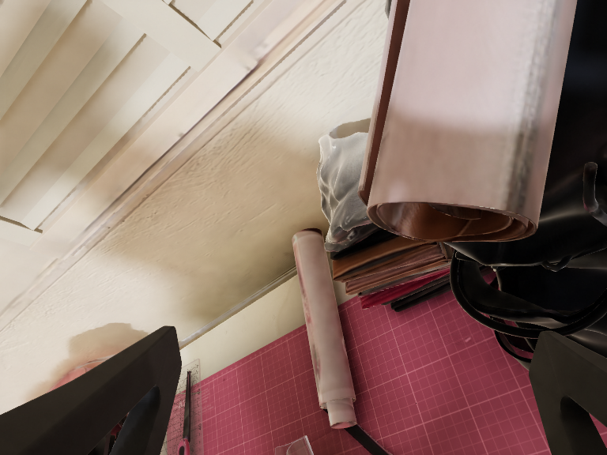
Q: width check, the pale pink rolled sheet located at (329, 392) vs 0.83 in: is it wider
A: Yes.
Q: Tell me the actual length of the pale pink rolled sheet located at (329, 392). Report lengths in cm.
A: Around 24.5 cm.
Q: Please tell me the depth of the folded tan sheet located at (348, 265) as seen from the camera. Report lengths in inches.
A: Around 17.1 in.
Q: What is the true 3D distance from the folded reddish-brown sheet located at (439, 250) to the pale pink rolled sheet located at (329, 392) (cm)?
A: Around 20.2 cm.
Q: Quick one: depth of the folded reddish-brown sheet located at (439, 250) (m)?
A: Around 0.386 m.
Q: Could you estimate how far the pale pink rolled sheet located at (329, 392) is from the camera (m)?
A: Around 0.479 m.
